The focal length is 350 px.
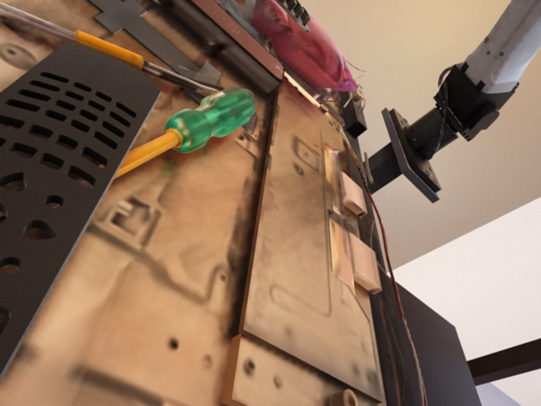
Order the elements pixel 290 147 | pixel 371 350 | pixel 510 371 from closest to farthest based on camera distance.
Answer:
pixel 371 350, pixel 290 147, pixel 510 371

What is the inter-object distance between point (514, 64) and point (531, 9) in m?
0.068

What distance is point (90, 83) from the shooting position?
0.162 m

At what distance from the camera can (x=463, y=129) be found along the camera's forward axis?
52.6 cm

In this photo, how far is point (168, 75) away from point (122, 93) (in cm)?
5.9

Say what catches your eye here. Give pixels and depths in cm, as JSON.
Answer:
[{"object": "metal plate", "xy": [281, 268], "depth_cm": 18.9}, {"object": "yellow-sleeved screwdriver shaft", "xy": [128, 56], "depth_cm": 20.0}, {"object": "reddish-brown electronic module", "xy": [220, 17], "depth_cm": 31.1}, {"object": "green-handled screwdriver", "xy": [239, 102], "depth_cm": 22.6}]

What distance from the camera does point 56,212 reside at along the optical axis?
4.47 inches

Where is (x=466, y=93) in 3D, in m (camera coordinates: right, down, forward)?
(0.277, -0.155, 0.496)

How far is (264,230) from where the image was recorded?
19.8cm

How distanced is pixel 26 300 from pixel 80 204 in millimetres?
37

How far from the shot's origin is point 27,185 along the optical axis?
0.374ft

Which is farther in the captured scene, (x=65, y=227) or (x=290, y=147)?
(x=290, y=147)

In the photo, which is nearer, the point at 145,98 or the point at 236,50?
the point at 145,98

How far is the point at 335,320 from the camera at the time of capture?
197mm

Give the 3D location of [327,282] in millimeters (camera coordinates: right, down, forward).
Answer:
(34, 48, 212)

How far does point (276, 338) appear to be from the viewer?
0.520 feet

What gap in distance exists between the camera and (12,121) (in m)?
0.130
